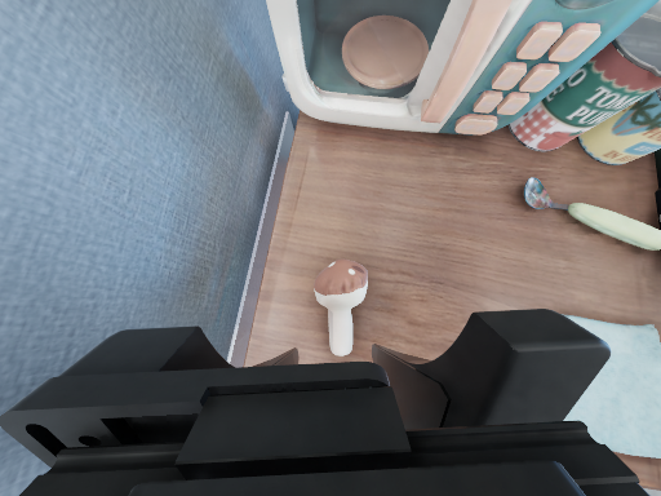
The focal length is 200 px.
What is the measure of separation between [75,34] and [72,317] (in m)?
0.174

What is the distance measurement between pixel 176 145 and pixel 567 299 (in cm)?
39.2

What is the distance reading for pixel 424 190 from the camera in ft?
0.687

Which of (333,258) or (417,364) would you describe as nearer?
(417,364)

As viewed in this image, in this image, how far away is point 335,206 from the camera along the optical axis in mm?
208

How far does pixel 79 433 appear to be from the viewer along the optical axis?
0.102ft

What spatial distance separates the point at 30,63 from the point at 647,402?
49.1cm

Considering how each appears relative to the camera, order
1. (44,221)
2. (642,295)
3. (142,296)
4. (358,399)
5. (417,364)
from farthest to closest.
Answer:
(642,295)
(142,296)
(44,221)
(417,364)
(358,399)

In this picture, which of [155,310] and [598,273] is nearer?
[155,310]

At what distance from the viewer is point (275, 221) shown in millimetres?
206

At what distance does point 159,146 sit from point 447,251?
0.277 metres

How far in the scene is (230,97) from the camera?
0.725 ft

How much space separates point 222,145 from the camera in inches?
8.58

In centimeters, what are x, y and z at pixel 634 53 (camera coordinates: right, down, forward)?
(22.2, -14.2, 14.3)

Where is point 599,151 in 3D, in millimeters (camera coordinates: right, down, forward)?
(281, -100, 204)

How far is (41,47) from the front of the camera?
0.107 metres

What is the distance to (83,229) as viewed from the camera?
127 millimetres
